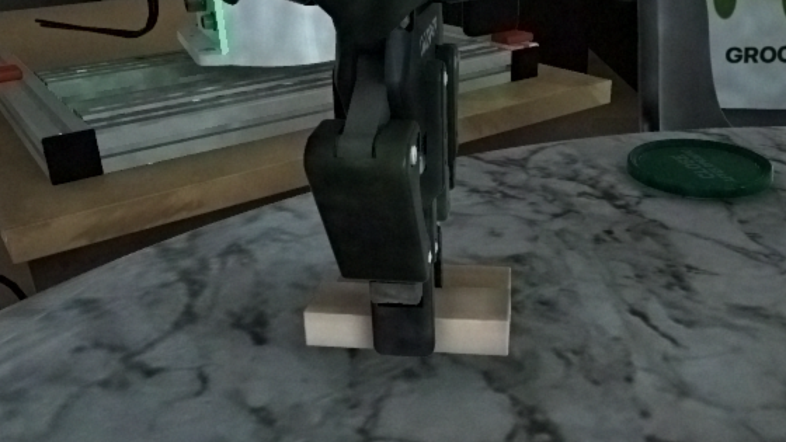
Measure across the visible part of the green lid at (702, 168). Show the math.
Actual span ≈ 8.8 cm
Endpoints: (626, 168), (773, 168)
Apparent span = 773 - 626 = 147 px
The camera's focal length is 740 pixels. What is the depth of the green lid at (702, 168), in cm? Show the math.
Depth = focal length × actual span / apparent span = 740 × 8.8 / 147 = 44.3 cm
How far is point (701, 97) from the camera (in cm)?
132.2
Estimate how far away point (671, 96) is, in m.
1.198
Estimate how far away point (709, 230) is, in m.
0.393
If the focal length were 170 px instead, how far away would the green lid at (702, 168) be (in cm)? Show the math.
Depth = focal length × actual span / apparent span = 170 × 8.8 / 147 = 10.2 cm
